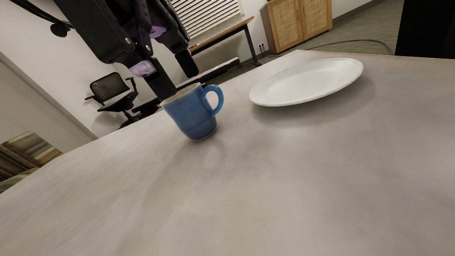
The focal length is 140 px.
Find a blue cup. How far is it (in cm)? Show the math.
Pixel: (194, 110)
Opposite edges: (176, 125), (221, 89)
Span in pixels = √((221 − 176)² + (125 − 89)²) = 58 px
Real span ≈ 7.9 cm
Depth = focal length × real span / span in pixels = 140 × 7.9 / 58 = 19.1 cm
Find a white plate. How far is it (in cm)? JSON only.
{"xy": [313, 78], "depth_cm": 20.0}
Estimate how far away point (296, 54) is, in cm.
37.5
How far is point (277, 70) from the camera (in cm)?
33.0
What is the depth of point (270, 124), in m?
0.16
